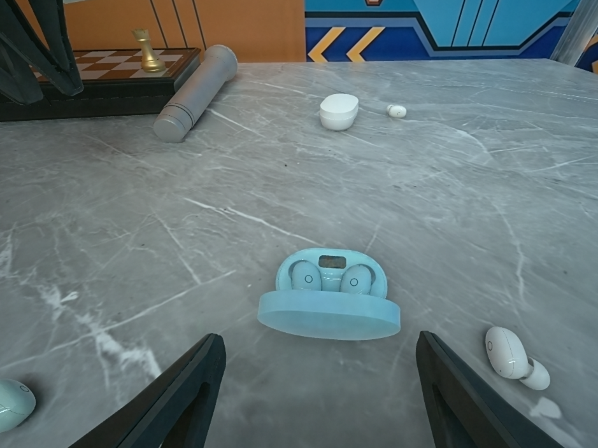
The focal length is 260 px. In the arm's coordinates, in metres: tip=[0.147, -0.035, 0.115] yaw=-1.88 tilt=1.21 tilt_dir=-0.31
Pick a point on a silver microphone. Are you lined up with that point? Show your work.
Silver microphone: at (225, 62)
Spot straight below the gripper: (321, 381)
Gap right in the image ≈ -0.152 m
Gap up in the image ≈ 0.396 m
Image right, in the arm's axes = (cos(yaw), sin(yaw)) = (cos(-1.88), sin(-1.88)) = (-0.304, -0.953)
Image up, in the arm's axes = (-sin(yaw), cos(yaw)) = (0.953, -0.304)
Move = gap right × image right + gap up × image up = -0.152 × (-0.304, -0.953) + 0.396 × (0.953, -0.304) = (0.424, 0.024) m
New position = tip + move = (0.147, -0.035) + (0.424, 0.024) = (0.571, -0.011) m
Length of the move = √(0.424² + 0.024²) = 0.425 m
Lined up (within 0.02 m)? 0.425 ≥ 0.02, so no
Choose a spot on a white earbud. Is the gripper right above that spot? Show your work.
White earbud: at (504, 355)
Spot straight below the gripper: (321, 381)
Gap right in the image ≈ 0.083 m
Gap up in the image ≈ 0.008 m
Image right, in the arm's axes = (cos(yaw), sin(yaw)) = (cos(-1.88), sin(-1.88)) = (-0.304, -0.953)
Image up, in the arm's axes = (-sin(yaw), cos(yaw)) = (0.953, -0.304)
Move = gap right × image right + gap up × image up = 0.083 × (-0.304, -0.953) + 0.008 × (0.953, -0.304) = (-0.018, -0.082) m
New position = tip + move = (0.147, -0.035) + (-0.018, -0.082) = (0.129, -0.117) m
Length of the move = √((-0.018)² + (-0.082)²) = 0.084 m
Lined up (within 0.02 m)? 0.084 ≥ 0.02, so no
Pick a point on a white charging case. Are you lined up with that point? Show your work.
White charging case: at (341, 105)
Spot straight below the gripper: (321, 381)
Gap right in the image ≈ 0.019 m
Gap up in the image ≈ 0.256 m
Image right, in the arm's axes = (cos(yaw), sin(yaw)) = (cos(-1.88), sin(-1.88)) = (-0.304, -0.953)
Image up, in the arm's axes = (-sin(yaw), cos(yaw)) = (0.953, -0.304)
Move = gap right × image right + gap up × image up = 0.019 × (-0.304, -0.953) + 0.256 × (0.953, -0.304) = (0.238, -0.096) m
New position = tip + move = (0.147, -0.035) + (0.238, -0.096) = (0.385, -0.131) m
Length of the move = √(0.238² + (-0.096)²) = 0.257 m
Lined up (within 0.02 m)? 0.257 ≥ 0.02, so no
